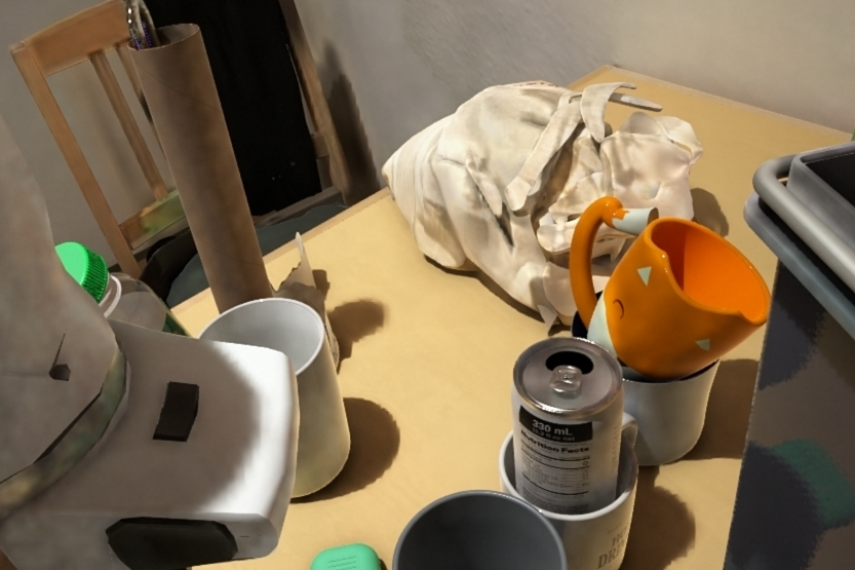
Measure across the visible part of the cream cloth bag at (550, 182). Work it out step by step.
True size ≈ 23.2 cm
Edge pixels: (446, 266), (653, 102)
Apparent size = √((653 − 446)² + (266 − 102)²) = 264 px
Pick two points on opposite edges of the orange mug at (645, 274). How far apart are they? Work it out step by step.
True size ≈ 12.1 cm
Edge pixels: (585, 209), (721, 357)
Apparent size = √((721 − 585)² + (357 − 209)²) = 201 px
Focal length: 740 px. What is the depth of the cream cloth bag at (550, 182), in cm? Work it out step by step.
Depth = focal length × true size / apparent size = 740 × 23.2 / 264 = 65.0 cm
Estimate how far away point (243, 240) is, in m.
0.533
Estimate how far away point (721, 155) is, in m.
0.773
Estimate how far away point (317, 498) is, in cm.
52.9
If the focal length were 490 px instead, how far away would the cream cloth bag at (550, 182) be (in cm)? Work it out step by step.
Depth = focal length × true size / apparent size = 490 × 23.2 / 264 = 43.1 cm
